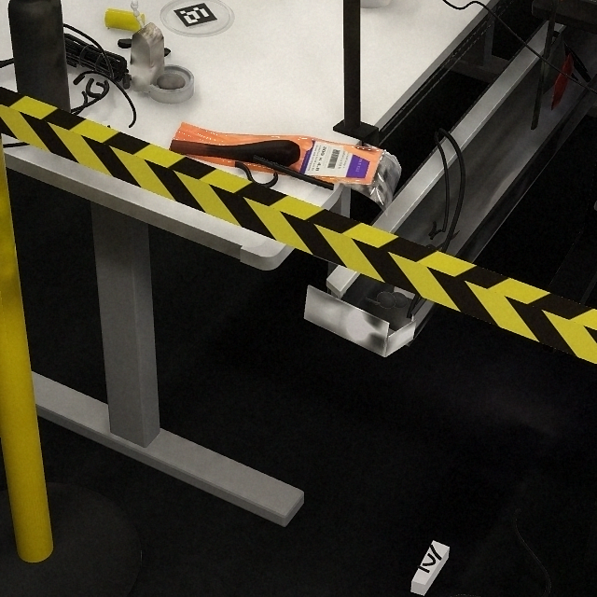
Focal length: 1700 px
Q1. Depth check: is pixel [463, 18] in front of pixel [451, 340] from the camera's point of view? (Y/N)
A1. Y

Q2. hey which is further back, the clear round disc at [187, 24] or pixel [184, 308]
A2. Pixel [184, 308]

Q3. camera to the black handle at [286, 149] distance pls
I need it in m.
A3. 2.47 meters

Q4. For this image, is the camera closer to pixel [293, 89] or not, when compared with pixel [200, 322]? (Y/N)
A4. Y

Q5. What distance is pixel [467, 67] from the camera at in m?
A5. 4.03 meters

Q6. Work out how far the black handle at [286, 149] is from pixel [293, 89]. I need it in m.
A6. 0.21 meters

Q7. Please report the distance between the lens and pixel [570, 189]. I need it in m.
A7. 3.72 meters

